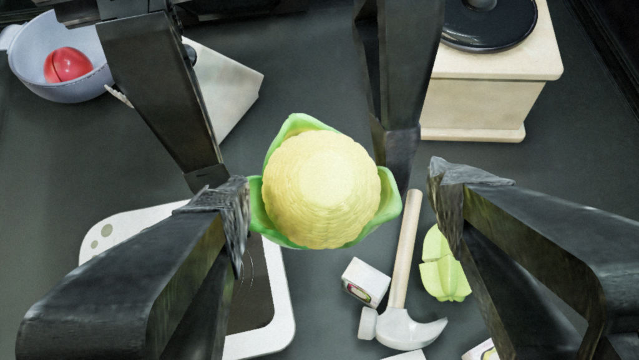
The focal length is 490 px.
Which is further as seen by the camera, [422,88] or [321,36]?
[321,36]

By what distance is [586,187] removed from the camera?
50.5 cm

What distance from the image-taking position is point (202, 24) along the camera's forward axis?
0.63 metres

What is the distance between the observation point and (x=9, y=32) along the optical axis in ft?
1.80

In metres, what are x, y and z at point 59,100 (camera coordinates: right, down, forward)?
(-0.282, -0.086, 0.534)

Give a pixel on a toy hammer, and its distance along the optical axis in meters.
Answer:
[389, 324], 0.415 meters

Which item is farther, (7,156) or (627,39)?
(627,39)

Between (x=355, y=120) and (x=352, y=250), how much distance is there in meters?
0.15

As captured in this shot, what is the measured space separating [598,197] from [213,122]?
1.308 feet

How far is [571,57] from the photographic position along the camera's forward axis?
0.59m

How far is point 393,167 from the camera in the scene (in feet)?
0.58

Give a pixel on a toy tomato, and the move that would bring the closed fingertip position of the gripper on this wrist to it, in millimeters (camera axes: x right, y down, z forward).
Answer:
[54,79], offset (-291, -106, 380)

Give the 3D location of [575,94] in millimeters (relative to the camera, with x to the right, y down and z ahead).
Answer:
(293, -98, 563)

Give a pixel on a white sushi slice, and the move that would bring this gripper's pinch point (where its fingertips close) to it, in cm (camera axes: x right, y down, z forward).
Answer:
(365,286), offset (3.5, 9.3, 27.0)

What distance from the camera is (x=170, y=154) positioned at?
0.16m

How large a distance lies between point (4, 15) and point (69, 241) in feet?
1.09

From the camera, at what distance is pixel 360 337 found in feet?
1.38

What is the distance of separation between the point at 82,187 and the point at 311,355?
11.58 inches

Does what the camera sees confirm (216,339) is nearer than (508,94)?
Yes

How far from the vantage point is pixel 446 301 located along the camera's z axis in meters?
0.45
